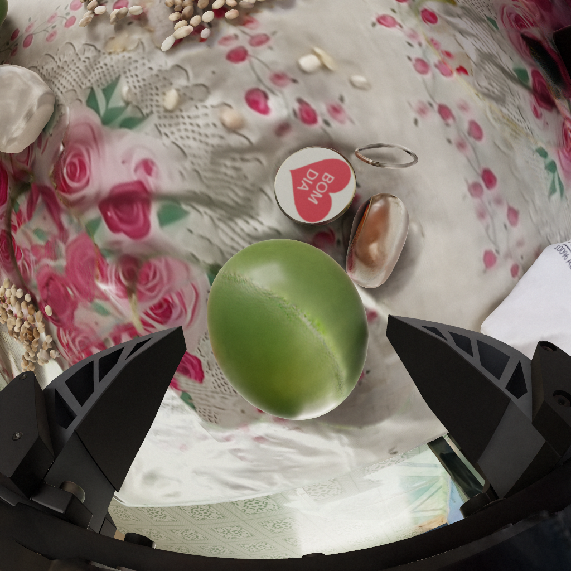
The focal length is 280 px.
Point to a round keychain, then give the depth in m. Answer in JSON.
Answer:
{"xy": [311, 187], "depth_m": 0.123}

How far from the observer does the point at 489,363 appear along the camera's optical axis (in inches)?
2.84

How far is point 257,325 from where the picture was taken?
0.325ft

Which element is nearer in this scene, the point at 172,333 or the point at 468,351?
the point at 468,351

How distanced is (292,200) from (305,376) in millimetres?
77

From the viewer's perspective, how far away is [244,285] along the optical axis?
10.2cm

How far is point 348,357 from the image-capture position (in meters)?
0.101

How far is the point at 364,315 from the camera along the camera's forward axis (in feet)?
0.359

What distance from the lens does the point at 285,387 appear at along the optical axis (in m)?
0.103

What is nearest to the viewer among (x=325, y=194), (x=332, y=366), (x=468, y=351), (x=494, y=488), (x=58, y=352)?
(x=494, y=488)

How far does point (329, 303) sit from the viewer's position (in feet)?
0.324

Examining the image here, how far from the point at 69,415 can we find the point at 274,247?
0.304ft

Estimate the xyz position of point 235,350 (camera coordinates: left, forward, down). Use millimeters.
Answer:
(19, 106, 25)

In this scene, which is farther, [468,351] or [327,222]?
[327,222]

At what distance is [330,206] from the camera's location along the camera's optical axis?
121 mm

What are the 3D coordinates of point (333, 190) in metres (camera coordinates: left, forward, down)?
(-0.021, 0.120, -0.042)

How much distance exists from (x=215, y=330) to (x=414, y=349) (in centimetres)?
7.7

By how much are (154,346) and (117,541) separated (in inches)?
2.75
